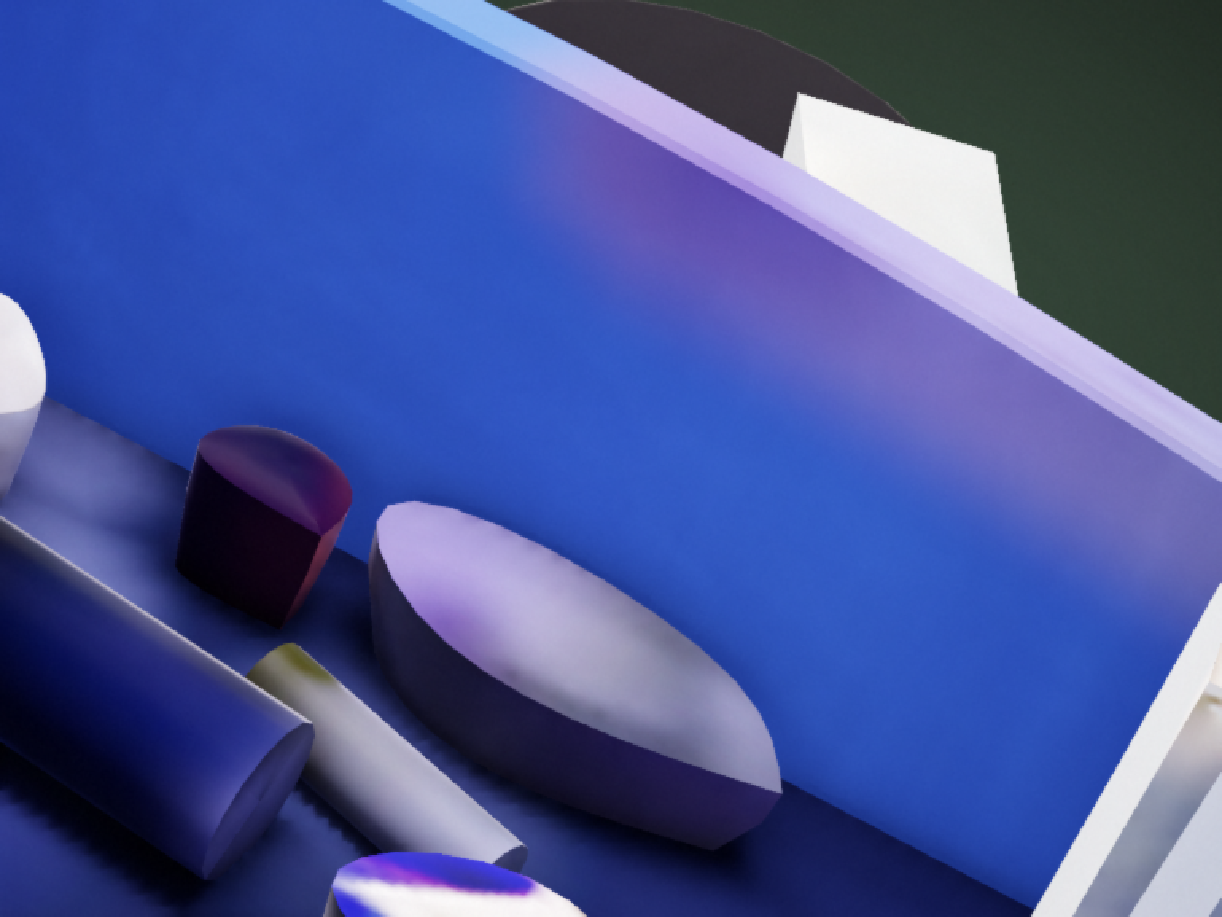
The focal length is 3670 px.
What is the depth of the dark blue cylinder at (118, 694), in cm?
92.7
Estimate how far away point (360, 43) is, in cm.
96.2
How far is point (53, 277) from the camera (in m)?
1.038
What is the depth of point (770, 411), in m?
0.978
